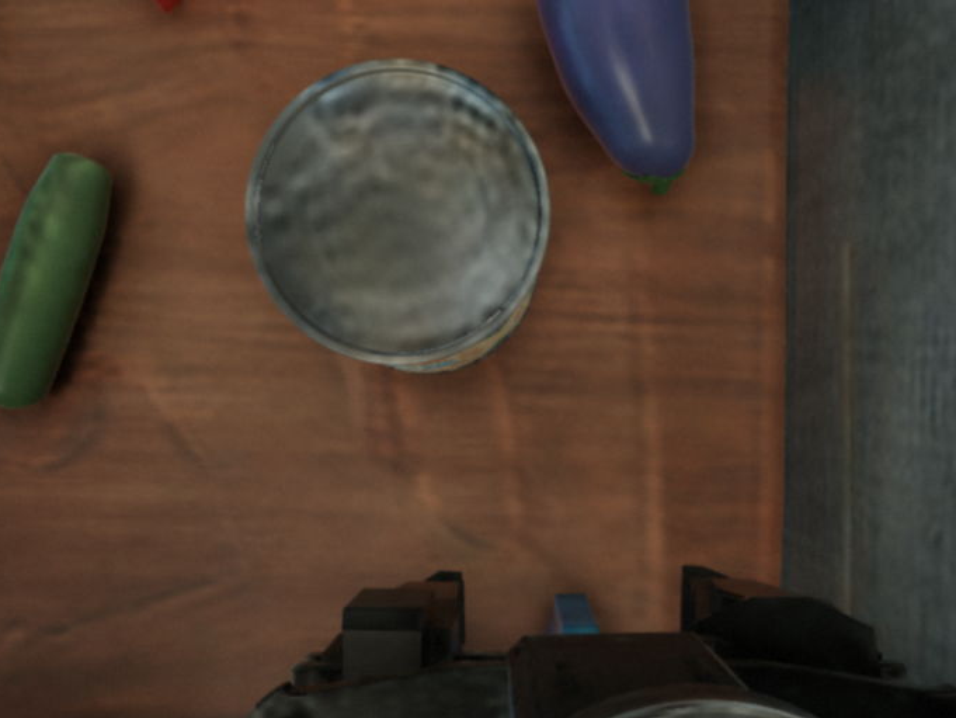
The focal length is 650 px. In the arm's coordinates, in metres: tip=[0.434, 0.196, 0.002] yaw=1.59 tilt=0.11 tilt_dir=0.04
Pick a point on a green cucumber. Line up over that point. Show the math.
Green cucumber: pixel (30, 321)
Spot straight below the gripper: (558, 572)
Gap right in the image: about -0.143 m
Gap up in the image: about 0.073 m
Image right, in the arm's axes = (cos(yaw), sin(yaw)) = (cos(1.59), sin(1.59)) = (-0.019, 1.000)
Image up, in the arm's axes = (-sin(yaw), cos(yaw)) = (-1.000, -0.019)
Move = gap right * image right + gap up * image up = -0.143 * (-0.019, 1.000) + 0.073 * (-1.000, -0.019) = (-0.070, -0.144) m
New position = tip + move = (0.434, 0.196) + (-0.070, -0.144) = (0.364, 0.052) m
Length of the move = sqrt((-0.070)^2 + (-0.144)^2) = 0.160 m
Lined up before the move (within 0.02 m)? 0.160 >= 0.02, so no
